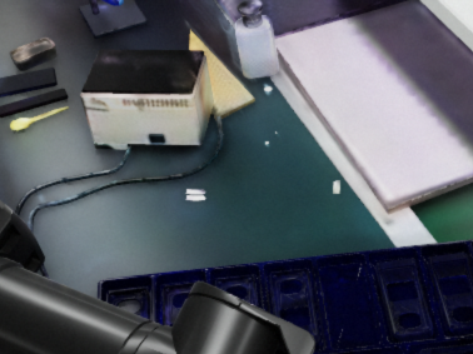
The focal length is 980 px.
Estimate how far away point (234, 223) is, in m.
1.131
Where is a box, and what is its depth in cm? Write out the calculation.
Position in the image: (184, 98)
Opposite edges: (81, 99), (213, 99)
Apparent size = 213 − 81 = 132 px
Physical size ≈ 16.5 cm
Distance = focal length × physical size ÷ apparent size = 980 × 16.5 ÷ 132 = 122.5 cm
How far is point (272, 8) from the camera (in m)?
1.409
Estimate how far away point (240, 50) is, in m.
1.286
